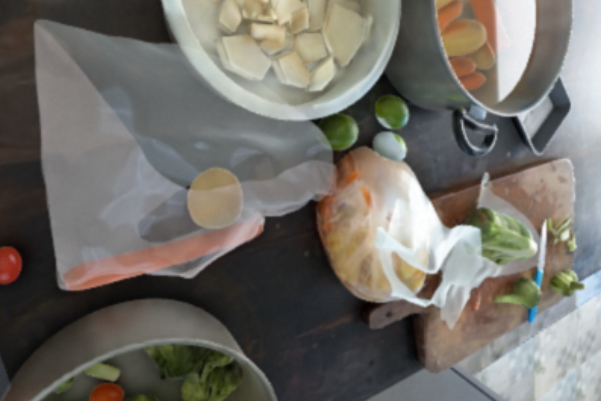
Operator: What does the clear bag at (141,138) measure across (centimeters)? Roughly is fine.
Robot: Approximately 22 centimetres
Operator: depth from camera for the clear bag at (141,138)
I need it in centimeters. Roughly is fine.
Robot: Approximately 35 centimetres
